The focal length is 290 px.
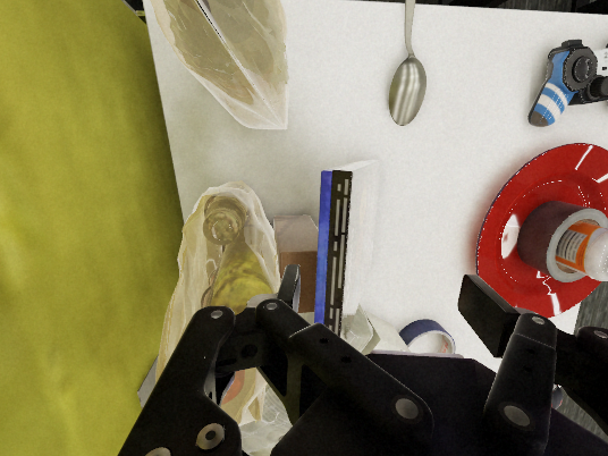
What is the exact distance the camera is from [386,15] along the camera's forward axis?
0.280 m

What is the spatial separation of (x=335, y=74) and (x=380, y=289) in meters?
0.269

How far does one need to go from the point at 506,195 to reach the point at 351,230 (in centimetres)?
27.8

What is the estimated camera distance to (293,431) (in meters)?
0.067

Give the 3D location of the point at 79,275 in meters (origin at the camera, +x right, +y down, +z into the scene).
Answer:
(-0.135, 0.028, 0.187)

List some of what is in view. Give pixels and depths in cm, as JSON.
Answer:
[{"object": "white bottle", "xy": [597, 246], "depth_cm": 30.5}, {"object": "blue tape roll", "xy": [423, 326], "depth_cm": 39.2}, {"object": "duct tape roll", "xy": [545, 217], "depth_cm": 35.4}, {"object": "dvd case", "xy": [345, 187], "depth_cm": 17.3}, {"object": "silver spoon", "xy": [408, 100], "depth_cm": 29.6}]

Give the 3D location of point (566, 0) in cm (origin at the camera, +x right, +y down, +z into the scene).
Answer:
(102.0, -88.3, 98.8)

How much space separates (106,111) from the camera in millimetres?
237

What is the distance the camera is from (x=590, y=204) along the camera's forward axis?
1.269 feet

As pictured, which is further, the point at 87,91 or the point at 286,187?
the point at 286,187

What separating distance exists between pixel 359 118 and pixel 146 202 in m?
0.236

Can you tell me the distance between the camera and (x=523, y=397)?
0.215 feet

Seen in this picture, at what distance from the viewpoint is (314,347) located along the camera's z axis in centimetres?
8.1

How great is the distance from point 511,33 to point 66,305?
18.77 inches

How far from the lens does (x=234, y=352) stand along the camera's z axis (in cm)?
10.3

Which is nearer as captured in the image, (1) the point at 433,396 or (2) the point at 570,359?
(1) the point at 433,396

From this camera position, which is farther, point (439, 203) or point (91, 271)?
point (439, 203)

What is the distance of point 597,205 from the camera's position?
0.384 metres
